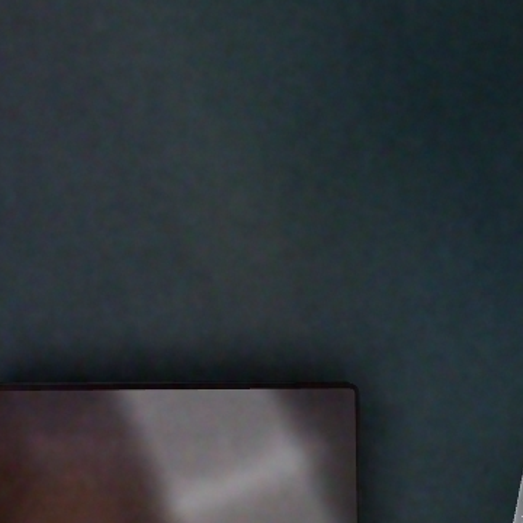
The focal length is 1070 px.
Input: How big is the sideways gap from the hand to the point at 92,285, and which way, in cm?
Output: Left by 1.5 centimeters
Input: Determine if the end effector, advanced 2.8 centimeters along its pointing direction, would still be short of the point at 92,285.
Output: Yes
